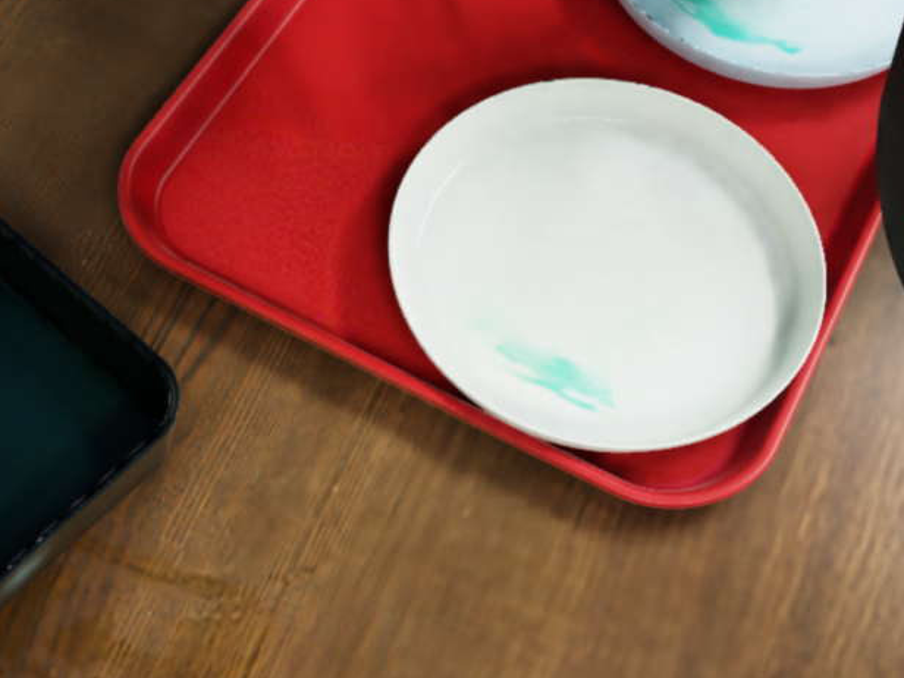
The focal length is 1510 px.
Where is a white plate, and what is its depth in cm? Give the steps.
Pixel: (556, 308)
Edges: (389, 264), (824, 264)
Size in pixels = 824 − 389 = 435 px
Physical size ≈ 18.4 cm
Depth = focal length × physical size ÷ size in pixels = 1510 × 18.4 ÷ 435 = 63.9 cm
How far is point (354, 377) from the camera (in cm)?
62.7
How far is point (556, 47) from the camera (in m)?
0.717
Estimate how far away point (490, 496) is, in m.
0.602
